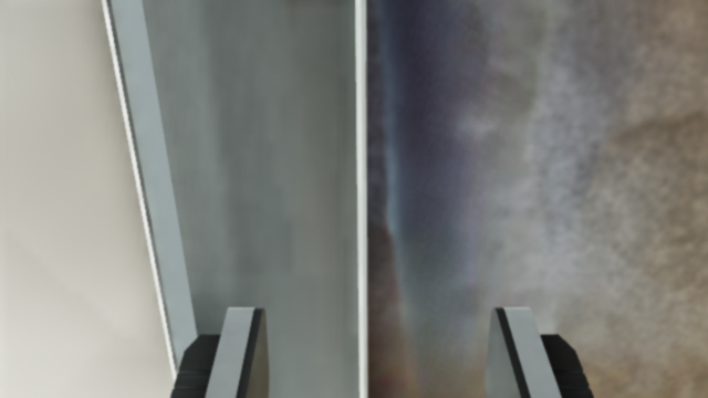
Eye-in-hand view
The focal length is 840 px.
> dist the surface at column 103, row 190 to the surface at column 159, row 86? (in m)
Roughly 0.039 metres
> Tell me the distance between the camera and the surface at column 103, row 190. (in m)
Roughly 0.257 metres
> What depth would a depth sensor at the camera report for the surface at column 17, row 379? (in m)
Roughly 0.299 metres
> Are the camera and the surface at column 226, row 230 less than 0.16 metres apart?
No
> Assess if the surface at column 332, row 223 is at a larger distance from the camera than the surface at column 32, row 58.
Yes
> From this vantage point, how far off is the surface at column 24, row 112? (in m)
Roughly 0.246 metres
